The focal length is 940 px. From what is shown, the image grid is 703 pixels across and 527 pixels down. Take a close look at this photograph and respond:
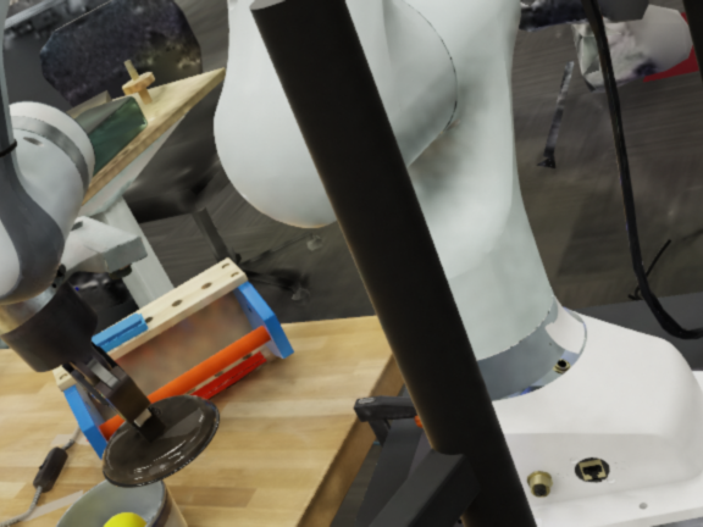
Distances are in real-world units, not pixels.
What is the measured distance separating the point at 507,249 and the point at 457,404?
0.916ft

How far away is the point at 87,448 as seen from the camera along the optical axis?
1.16 m

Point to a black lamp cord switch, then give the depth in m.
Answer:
[53,464], 1.126 m

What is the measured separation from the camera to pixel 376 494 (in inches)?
34.29

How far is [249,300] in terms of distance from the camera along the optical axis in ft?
3.58

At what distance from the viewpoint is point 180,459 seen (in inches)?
34.04

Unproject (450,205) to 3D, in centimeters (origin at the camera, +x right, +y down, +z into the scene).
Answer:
(6.4, -3.7, 60.9)

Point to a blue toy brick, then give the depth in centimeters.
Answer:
(139, 325), 108.4 centimeters

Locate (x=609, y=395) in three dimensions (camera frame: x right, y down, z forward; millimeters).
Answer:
(173, 89, 638)

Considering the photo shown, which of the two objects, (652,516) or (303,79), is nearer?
(303,79)

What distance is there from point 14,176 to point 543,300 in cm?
36.4

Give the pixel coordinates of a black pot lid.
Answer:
(136, 454)

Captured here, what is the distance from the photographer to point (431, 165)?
24.62 inches

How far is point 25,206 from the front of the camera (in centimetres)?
62.6

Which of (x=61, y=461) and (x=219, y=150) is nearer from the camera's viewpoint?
(x=219, y=150)

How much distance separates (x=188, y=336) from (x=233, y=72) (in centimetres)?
69.7

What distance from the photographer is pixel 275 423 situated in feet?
3.43

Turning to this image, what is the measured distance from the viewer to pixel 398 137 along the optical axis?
1.719 ft

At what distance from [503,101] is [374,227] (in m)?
0.32

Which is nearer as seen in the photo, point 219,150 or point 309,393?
point 219,150
